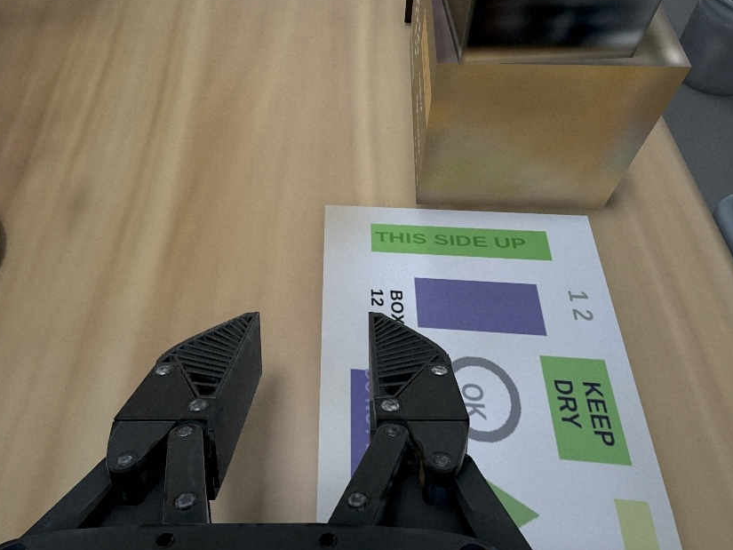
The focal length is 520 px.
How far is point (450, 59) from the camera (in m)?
0.214
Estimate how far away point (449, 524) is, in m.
0.110
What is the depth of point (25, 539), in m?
0.077
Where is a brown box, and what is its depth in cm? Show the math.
Pixel: (585, 110)
Endpoints: (411, 95), (670, 100)
Apparent size = √((670 − 411)² + (100 − 95)²) = 259 px
Real size ≈ 12.6 cm
Depth = focal length × real size / apparent size = 520 × 12.6 / 259 = 25.3 cm
